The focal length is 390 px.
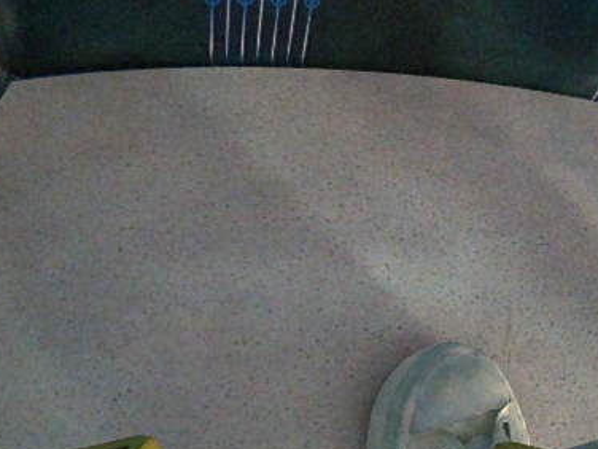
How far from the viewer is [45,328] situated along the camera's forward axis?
9.60 inches

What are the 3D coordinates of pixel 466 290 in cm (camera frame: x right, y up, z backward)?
(13.5, -5.5, -29.5)

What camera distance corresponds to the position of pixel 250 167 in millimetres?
348

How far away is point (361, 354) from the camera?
26.1 centimetres

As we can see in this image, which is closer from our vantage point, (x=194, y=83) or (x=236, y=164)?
(x=236, y=164)

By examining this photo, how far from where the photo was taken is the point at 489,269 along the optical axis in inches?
12.10

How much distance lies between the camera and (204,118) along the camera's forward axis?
1.244 feet

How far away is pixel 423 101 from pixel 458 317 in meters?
0.268

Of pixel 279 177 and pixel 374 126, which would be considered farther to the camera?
pixel 374 126

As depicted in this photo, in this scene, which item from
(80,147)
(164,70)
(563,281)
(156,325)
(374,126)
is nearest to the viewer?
(156,325)

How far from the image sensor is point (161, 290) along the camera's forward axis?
274mm

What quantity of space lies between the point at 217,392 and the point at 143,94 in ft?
1.039

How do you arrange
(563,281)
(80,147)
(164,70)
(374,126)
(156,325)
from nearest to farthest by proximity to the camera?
1. (156,325)
2. (563,281)
3. (80,147)
4. (374,126)
5. (164,70)

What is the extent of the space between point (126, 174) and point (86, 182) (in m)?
0.039

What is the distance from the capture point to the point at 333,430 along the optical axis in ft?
0.754

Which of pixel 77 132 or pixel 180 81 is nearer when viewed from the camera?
pixel 77 132

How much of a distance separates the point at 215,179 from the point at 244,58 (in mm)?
191

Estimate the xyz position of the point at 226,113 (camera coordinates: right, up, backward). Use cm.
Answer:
(-7.5, 11.2, -38.6)

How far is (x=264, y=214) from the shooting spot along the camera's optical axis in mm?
321

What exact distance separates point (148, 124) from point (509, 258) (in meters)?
0.368

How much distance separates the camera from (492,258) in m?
0.314

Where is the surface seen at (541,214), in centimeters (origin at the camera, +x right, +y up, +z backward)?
(24.8, 0.7, -34.9)

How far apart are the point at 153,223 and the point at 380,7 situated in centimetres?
33.5
